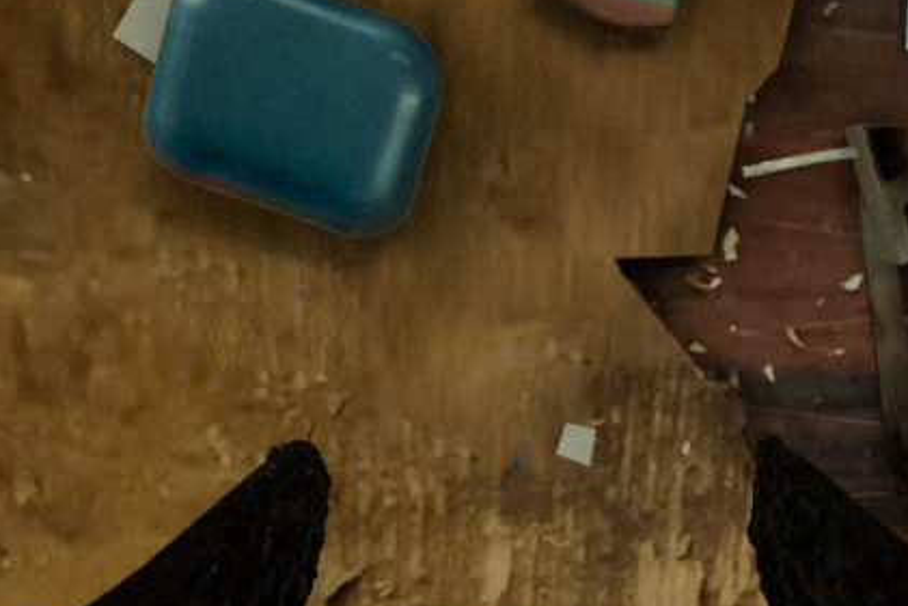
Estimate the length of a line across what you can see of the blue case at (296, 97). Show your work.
Actual size: about 5.3 cm
Opposite edges: (157, 50), (429, 143)
Size in the image = sqrt((429 - 157)^2 + (143 - 50)^2) = 287 px
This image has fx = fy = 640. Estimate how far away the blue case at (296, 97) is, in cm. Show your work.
Distance = focal length * actual size / size in the image = 640 * 5.3 / 287 = 11.8 cm
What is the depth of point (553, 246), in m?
0.146
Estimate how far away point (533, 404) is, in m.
0.151
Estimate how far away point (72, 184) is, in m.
0.142
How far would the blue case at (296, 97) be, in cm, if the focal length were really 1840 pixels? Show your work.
Distance = focal length * actual size / size in the image = 1840 * 5.3 / 287 = 34.0 cm
